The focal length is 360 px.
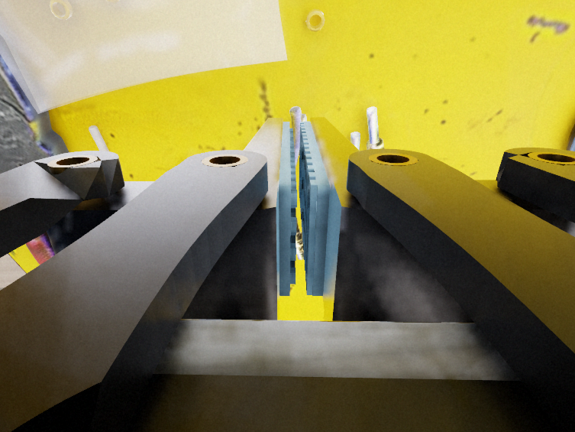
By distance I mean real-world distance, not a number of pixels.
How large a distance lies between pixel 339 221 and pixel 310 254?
0.059 ft

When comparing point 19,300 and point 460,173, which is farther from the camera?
point 460,173

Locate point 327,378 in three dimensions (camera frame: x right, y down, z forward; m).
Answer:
(0.002, 0.010, 0.020)

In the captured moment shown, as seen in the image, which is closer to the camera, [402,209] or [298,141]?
[402,209]

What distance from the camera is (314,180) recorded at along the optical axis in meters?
0.059

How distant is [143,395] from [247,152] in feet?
0.120

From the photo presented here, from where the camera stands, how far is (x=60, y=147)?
146mm

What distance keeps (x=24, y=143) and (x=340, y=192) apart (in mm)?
143

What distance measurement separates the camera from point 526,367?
0.76 inches

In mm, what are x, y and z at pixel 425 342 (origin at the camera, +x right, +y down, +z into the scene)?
(9, 9, 24)

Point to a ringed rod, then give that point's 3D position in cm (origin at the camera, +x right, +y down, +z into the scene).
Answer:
[372,144], at (3.3, -2.8, 14.6)

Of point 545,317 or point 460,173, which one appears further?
point 460,173

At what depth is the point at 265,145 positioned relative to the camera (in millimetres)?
78

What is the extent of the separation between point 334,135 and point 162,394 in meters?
0.076

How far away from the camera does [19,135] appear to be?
135mm

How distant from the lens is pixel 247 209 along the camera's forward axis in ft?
0.129

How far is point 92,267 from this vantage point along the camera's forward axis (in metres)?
0.023

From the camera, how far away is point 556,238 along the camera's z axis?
27 mm
